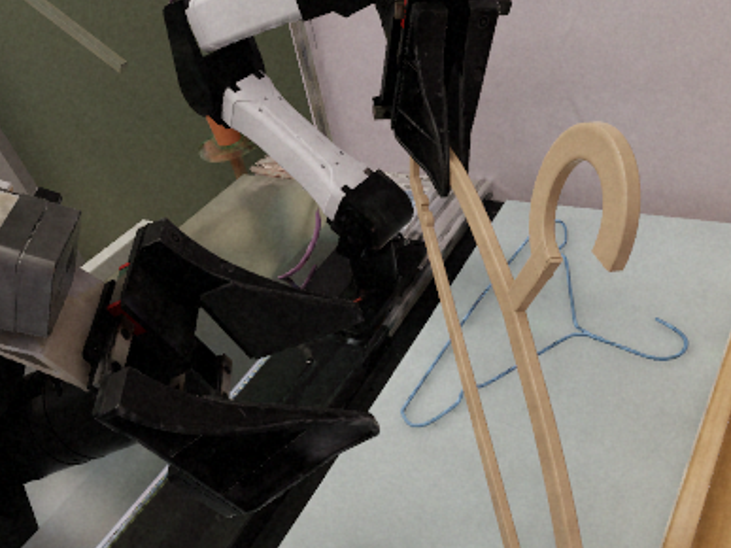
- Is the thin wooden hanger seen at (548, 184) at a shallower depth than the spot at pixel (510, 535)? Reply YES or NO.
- YES
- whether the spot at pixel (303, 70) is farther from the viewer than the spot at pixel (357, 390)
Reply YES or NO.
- YES
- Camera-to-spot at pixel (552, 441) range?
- About 11.0 in from the camera.
